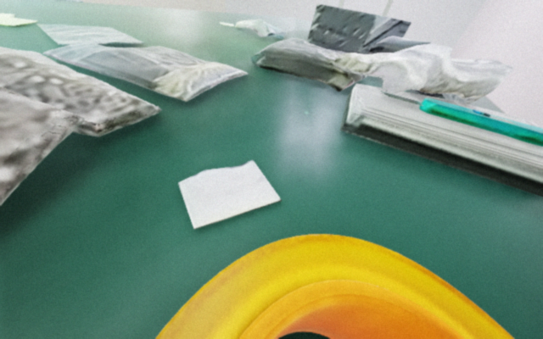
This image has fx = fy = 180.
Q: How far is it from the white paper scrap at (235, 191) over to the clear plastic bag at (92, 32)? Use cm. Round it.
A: distance from the white paper scrap at (235, 191) to the clear plastic bag at (92, 32) is roughly 49 centimetres
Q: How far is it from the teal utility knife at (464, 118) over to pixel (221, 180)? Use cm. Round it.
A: distance from the teal utility knife at (464, 118) to pixel (221, 180) is roughly 30 centimetres
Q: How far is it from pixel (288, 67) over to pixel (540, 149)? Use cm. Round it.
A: distance from pixel (288, 67) to pixel (540, 149) is roughly 35 centimetres
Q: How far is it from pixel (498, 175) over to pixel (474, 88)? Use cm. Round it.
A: distance from pixel (498, 175) to pixel (474, 88) is roughly 14 centimetres
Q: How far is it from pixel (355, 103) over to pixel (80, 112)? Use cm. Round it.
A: distance from pixel (355, 103) to pixel (80, 112) is roughly 27 centimetres
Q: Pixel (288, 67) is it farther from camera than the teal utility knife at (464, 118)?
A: Yes
